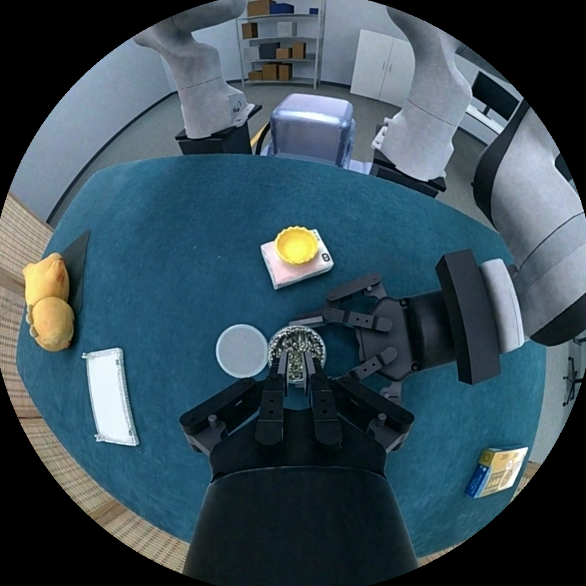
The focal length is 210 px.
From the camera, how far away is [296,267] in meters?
0.234

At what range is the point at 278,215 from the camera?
0.952ft

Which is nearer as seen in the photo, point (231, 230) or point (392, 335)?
point (392, 335)

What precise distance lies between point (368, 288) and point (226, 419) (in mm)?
166

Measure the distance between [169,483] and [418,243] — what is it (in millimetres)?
510

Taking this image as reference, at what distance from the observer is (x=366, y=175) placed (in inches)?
12.83

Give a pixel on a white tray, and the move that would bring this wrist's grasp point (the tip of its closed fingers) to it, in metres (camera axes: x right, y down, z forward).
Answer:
(118, 414), offset (-0.252, 0.112, 0.015)

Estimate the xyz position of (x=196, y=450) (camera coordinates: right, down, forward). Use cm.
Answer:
(-5.6, 9.0, 8.6)

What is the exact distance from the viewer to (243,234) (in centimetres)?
27.9

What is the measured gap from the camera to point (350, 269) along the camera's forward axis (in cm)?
26.2

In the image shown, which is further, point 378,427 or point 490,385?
point 490,385

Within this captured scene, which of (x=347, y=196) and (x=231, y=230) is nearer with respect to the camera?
(x=231, y=230)

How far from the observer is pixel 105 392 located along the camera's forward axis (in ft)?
0.641

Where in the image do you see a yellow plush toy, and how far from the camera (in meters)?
(56, 305), 0.183 meters

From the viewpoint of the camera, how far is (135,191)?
0.325 metres

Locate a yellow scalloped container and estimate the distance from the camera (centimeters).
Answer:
(290,242), 24.1 centimeters

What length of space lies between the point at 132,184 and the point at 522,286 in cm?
66.1

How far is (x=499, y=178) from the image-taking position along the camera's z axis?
8.9 centimetres

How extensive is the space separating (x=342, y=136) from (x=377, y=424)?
56.0 centimetres

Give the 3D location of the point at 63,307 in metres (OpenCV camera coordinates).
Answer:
(-0.390, 0.025, 0.197)
